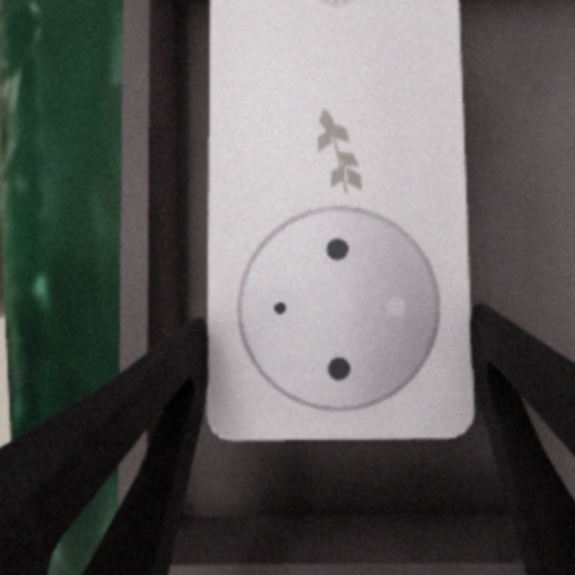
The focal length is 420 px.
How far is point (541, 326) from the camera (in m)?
0.154
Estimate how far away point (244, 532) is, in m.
0.143
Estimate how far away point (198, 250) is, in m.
0.159
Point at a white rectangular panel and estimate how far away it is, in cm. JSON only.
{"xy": [351, 257], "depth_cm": 11.2}
